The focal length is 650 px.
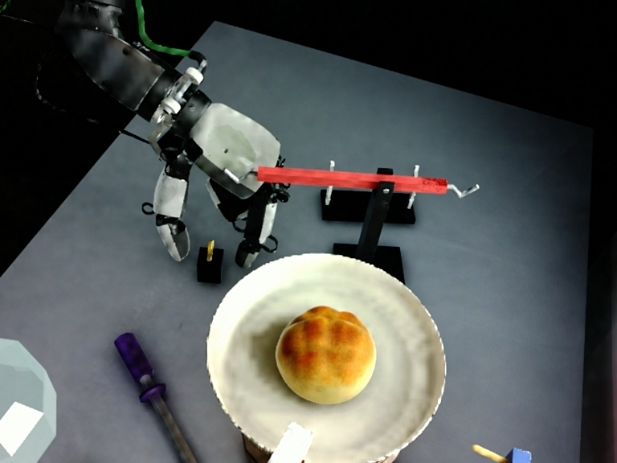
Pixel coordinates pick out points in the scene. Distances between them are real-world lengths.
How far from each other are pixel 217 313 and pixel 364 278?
14.2cm

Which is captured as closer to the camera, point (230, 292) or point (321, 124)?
point (230, 292)

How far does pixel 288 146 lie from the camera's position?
33.31 inches

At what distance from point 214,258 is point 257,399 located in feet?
0.651

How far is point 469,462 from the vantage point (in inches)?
23.33

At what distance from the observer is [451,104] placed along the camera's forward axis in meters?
0.946

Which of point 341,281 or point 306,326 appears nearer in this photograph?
point 306,326

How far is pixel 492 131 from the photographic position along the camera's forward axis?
91.5cm

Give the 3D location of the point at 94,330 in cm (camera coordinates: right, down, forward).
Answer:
(-21.1, 9.8, 63.8)

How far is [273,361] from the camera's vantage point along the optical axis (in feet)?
1.778

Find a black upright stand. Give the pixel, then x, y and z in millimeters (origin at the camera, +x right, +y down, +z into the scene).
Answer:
(375,221), at (65, -10, 624)

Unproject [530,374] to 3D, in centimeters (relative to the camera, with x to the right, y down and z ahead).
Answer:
(22.7, 14.6, 66.1)

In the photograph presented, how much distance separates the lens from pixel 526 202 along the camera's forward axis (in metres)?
0.827

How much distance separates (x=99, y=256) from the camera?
0.697 metres

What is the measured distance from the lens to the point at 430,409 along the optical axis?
0.510 m

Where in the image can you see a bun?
(311, 347)

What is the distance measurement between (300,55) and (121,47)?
1.457 ft

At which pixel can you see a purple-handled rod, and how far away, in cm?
(144, 367), 59.2 cm

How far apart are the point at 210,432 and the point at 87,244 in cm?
25.7

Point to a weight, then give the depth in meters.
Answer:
(210, 272), 0.676 meters

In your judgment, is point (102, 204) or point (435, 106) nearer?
point (102, 204)
